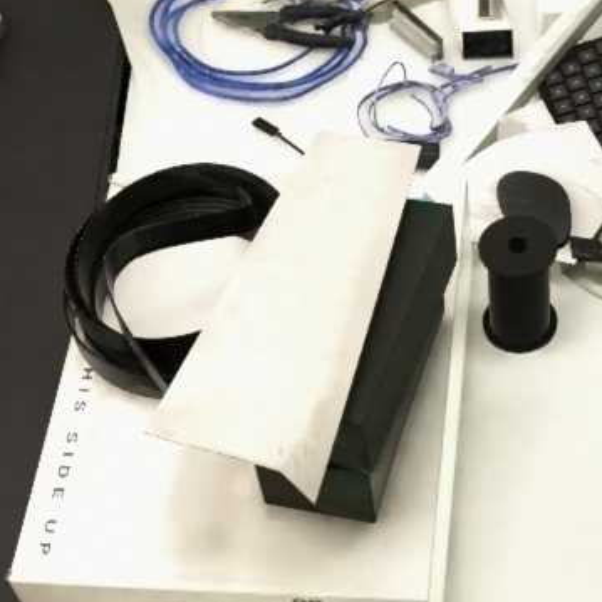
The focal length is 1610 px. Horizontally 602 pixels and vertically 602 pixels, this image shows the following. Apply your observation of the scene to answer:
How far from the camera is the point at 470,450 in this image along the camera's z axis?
138.1 centimetres

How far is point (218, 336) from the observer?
3.838 ft

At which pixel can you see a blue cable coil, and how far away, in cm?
[166, 49], 172.1 cm

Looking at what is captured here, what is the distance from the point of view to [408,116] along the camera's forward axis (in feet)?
5.379

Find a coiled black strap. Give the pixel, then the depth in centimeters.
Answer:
(150, 210), 140.7 centimeters

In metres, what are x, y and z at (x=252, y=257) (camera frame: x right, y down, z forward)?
(-0.036, -0.032, 1.207)

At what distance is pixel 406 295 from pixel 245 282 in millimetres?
121

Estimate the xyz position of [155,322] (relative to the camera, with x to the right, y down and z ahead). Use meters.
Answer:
(-0.123, 0.019, 1.365)

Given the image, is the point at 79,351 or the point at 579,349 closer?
the point at 79,351

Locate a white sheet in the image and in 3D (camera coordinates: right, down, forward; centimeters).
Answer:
[304, 337], at (0.2, 2.6, 114.7)

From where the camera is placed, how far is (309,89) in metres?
1.674

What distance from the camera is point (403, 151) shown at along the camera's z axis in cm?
123.9

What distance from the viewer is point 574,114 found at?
5.103 ft

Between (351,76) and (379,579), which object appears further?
(351,76)

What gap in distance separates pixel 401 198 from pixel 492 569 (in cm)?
32.2

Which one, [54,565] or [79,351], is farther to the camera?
[79,351]

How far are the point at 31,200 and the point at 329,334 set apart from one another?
0.549 meters

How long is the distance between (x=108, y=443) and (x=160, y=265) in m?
0.185

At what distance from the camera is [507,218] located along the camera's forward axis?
54.86 inches

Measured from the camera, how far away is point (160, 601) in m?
1.220
